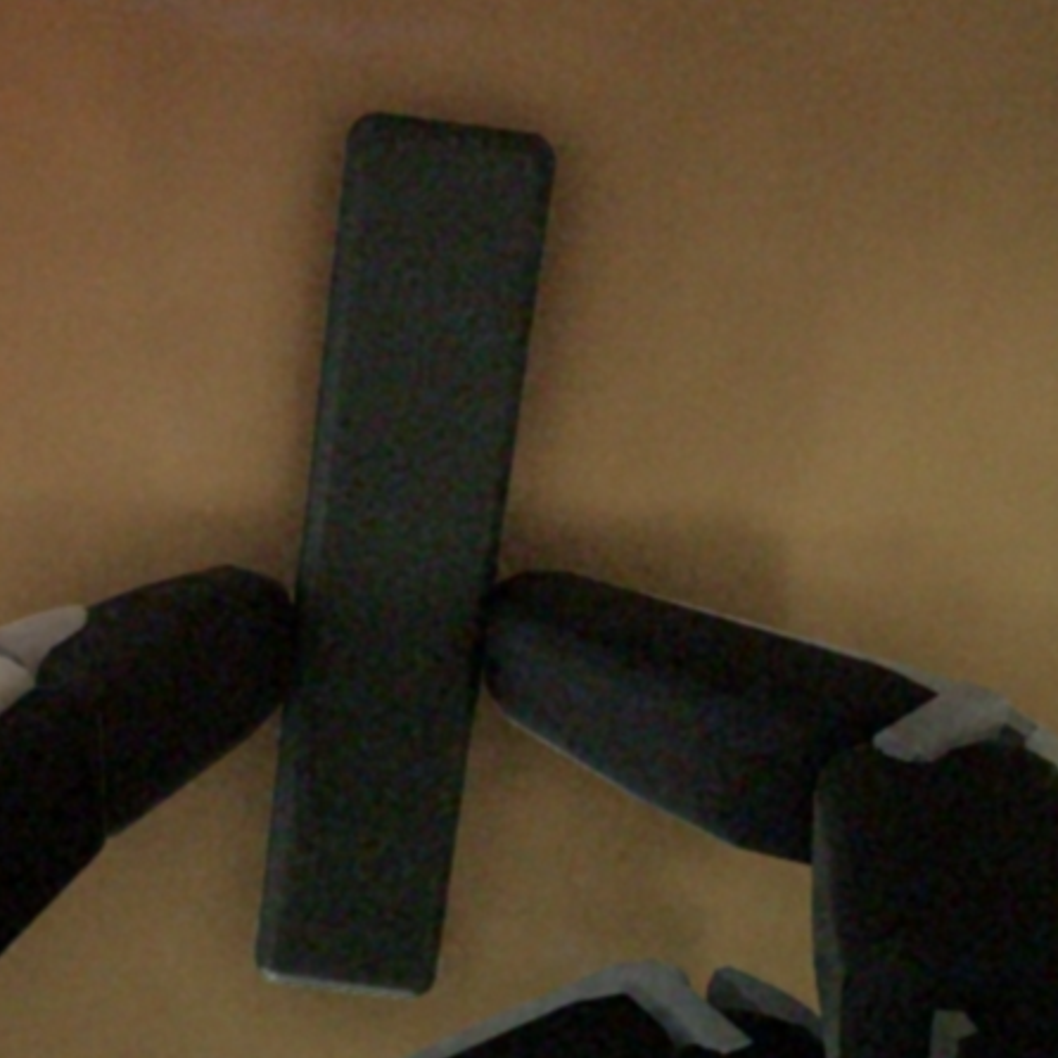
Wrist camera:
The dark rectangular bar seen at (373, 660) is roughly 0.020m across.
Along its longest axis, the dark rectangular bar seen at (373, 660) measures 0.088m.
